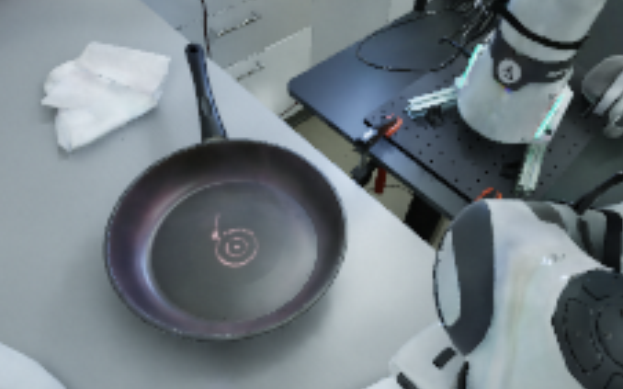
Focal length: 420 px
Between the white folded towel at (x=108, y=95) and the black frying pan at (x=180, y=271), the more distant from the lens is the white folded towel.
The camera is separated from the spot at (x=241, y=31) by one thousand four hundred thirty-nine millimetres.
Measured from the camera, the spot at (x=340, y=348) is five hundred forty-seven millimetres away.
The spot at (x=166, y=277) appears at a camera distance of six hundred five millimetres.
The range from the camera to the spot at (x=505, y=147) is six hundred eighty-seven millimetres.
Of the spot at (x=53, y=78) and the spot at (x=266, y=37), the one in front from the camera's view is the spot at (x=53, y=78).
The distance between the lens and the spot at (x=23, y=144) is seven hundred thirty-nine millimetres.
